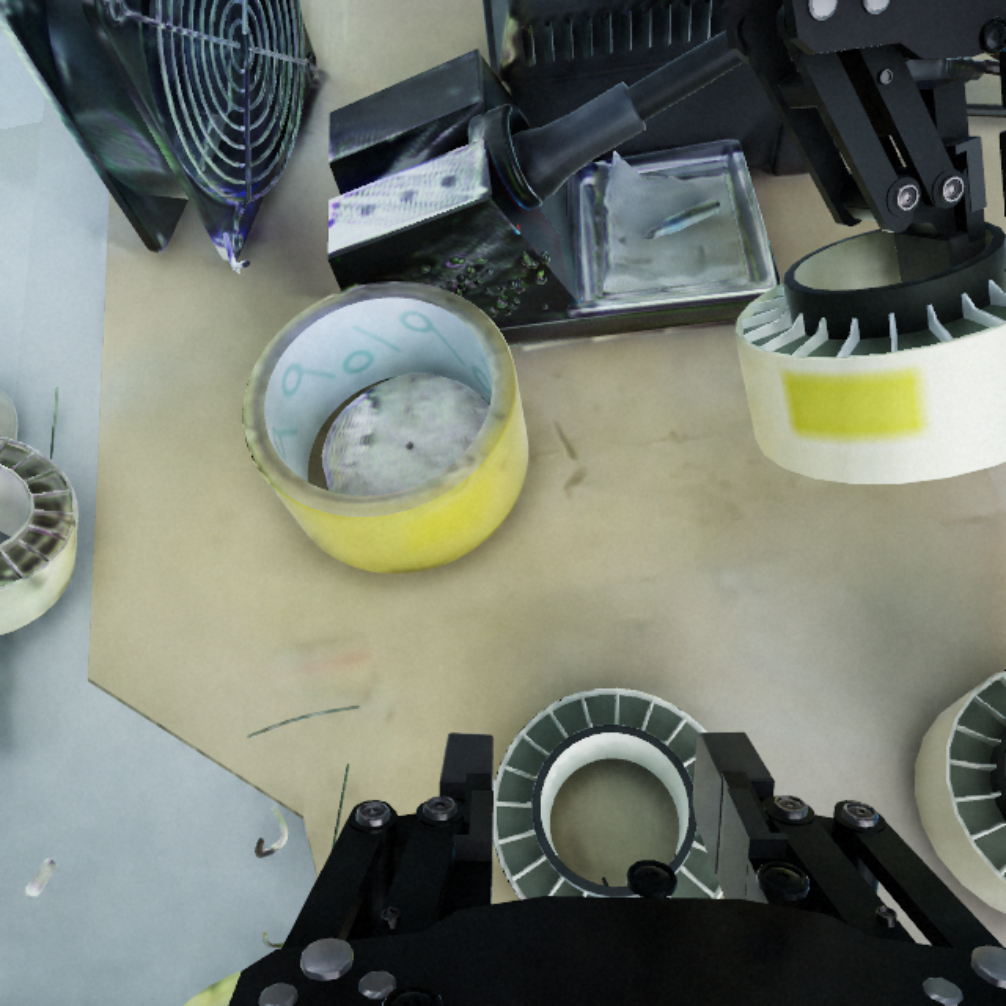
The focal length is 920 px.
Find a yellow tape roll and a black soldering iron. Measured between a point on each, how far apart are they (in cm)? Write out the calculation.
Yellow tape roll: pixel (418, 527), depth ≈ 28.5 cm
Black soldering iron: pixel (546, 156), depth ≈ 30.7 cm
Difference in the image plane ≈ 12.9 cm
Depth difference = 30.7 - 28.5 = 2.2 cm
Straight-line distance = √(difference in the image plane² + depth difference²) = √(12.9² + 2.2²) = 13.1 cm
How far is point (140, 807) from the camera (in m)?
0.295
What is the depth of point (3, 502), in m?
0.326
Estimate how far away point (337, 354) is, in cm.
32.8
